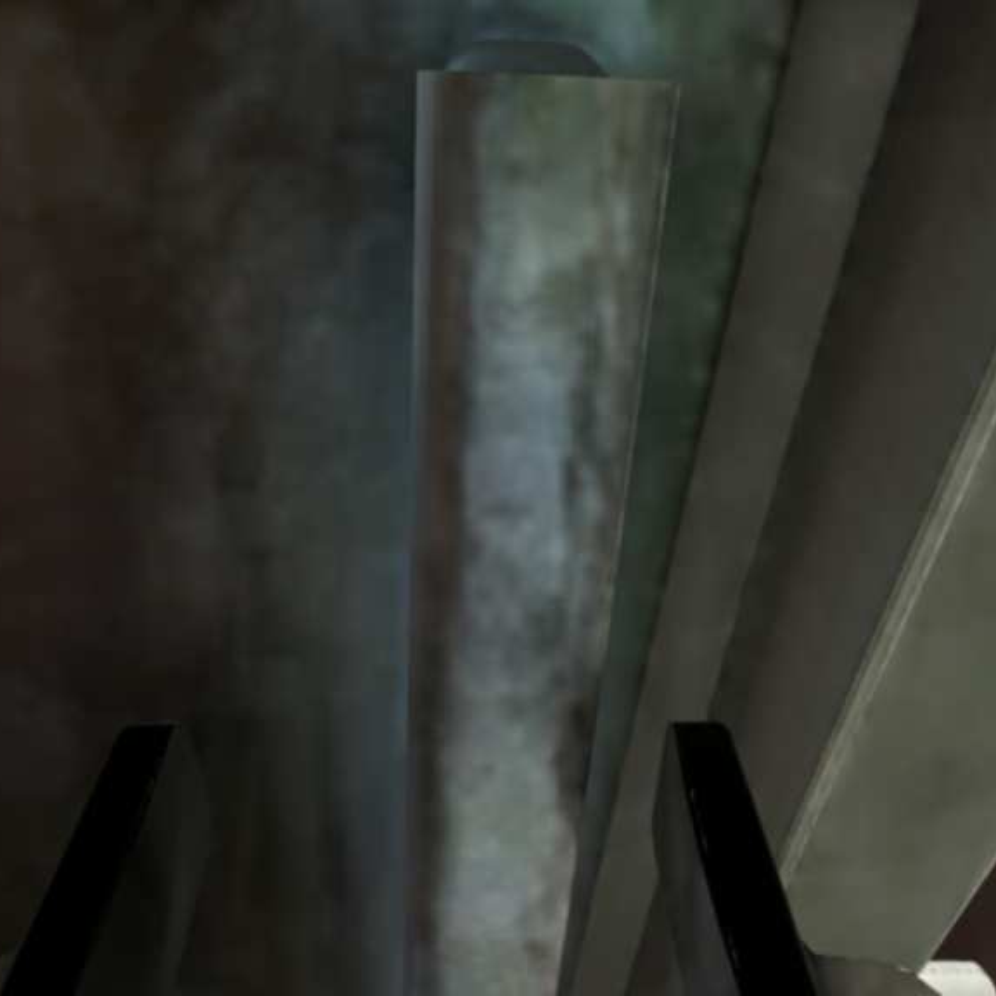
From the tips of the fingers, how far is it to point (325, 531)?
3.3 cm.
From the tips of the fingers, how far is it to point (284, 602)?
3.4 cm.
